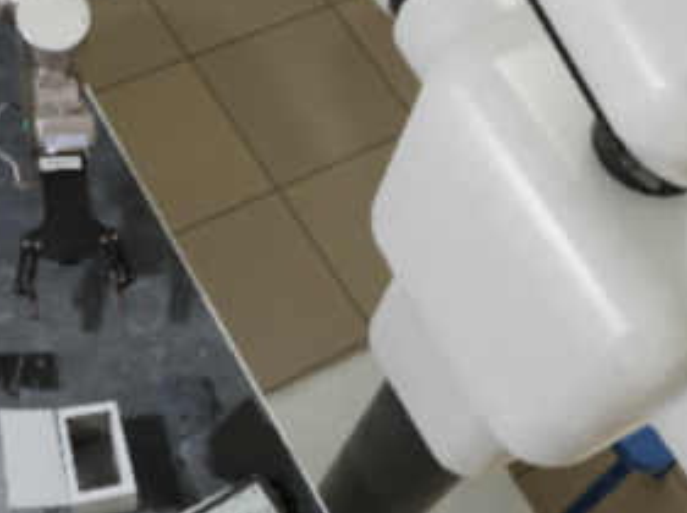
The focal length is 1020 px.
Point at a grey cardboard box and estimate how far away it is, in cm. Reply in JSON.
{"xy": [86, 431], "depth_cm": 97.1}
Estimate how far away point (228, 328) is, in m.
1.883
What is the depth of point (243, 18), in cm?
219.3
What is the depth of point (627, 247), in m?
0.576
